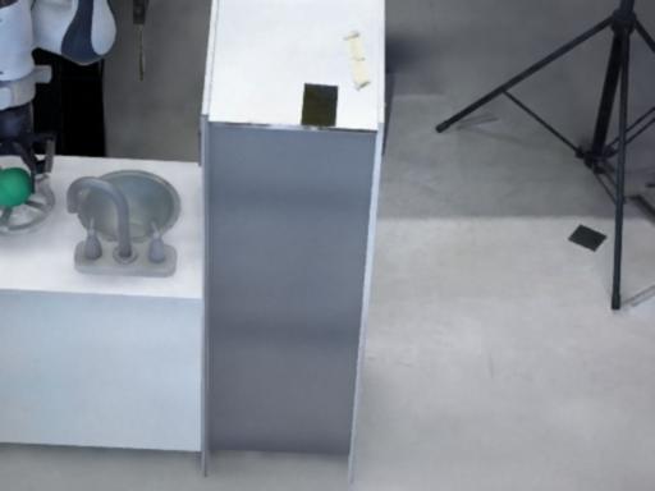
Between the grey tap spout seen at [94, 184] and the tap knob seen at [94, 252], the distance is 13 centimeters.
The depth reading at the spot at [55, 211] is 329 centimeters.
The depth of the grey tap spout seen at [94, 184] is 311 centimeters.
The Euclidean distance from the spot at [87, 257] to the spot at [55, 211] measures 13 centimeters.
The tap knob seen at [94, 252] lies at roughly 319 centimeters from the camera.
